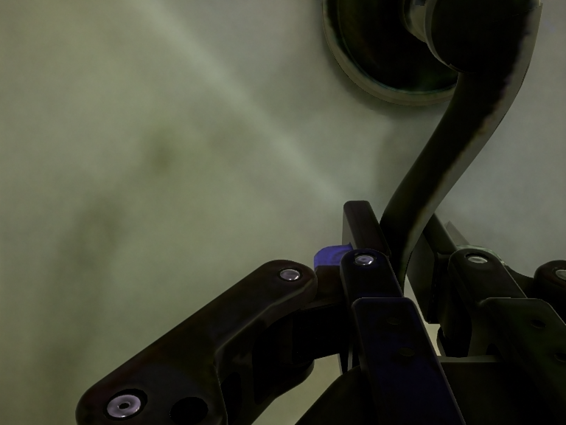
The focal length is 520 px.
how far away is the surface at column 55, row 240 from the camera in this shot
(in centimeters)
Approx. 20.1 centimetres
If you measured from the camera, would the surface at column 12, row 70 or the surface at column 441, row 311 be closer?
The surface at column 441, row 311
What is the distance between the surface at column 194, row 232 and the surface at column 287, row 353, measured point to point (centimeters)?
Approx. 9.2 centimetres
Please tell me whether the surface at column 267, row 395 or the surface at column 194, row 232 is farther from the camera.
The surface at column 194, row 232
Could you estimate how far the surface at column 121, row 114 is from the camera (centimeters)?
Approx. 18.0 centimetres
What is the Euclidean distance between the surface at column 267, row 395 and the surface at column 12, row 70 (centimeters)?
Approx. 13.8 centimetres
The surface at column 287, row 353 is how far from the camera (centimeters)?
Approx. 11.8 centimetres
